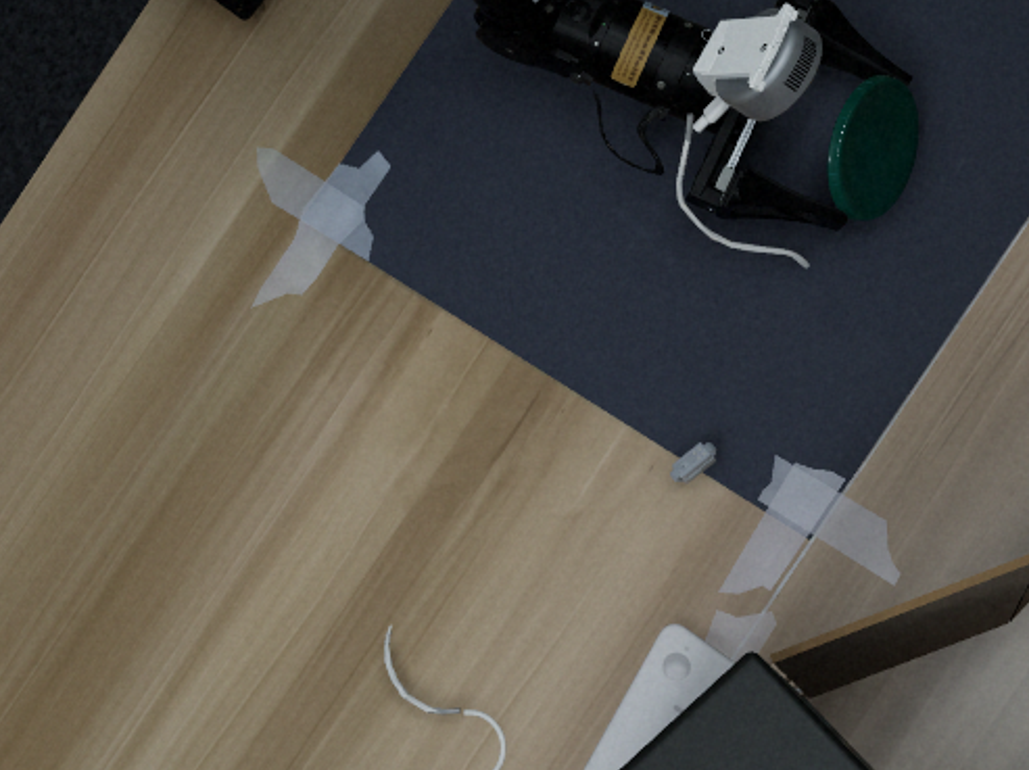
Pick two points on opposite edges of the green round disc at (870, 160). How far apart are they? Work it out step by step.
Actual span ≈ 8.7 cm
Opposite edges: (855, 220), (891, 77)
Span in the image = √((891 - 855)² + (220 - 77)²) = 147 px
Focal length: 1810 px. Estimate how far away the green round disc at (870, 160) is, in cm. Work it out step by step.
Distance from the camera = focal length · actual span / span in the image = 1810 · 8.7 / 147 = 107.1 cm
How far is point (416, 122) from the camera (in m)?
1.239
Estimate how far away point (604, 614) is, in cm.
113.3
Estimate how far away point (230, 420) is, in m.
1.238
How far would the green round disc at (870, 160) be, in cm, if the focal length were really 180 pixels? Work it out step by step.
Distance from the camera = focal length · actual span / span in the image = 180 · 8.7 / 147 = 10.7 cm
